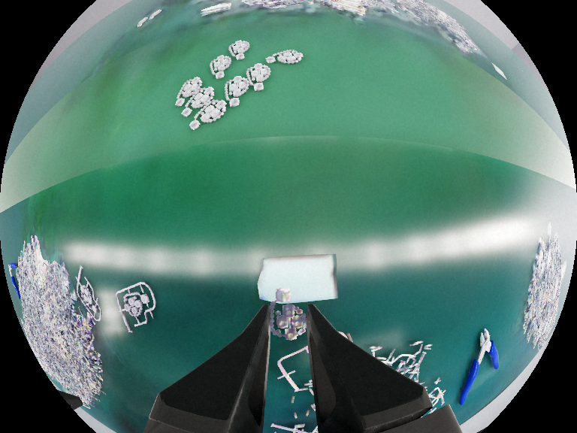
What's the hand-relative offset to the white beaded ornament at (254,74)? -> Left by 0.028 meters, up by 0.154 meters and forward by 0.093 meters.
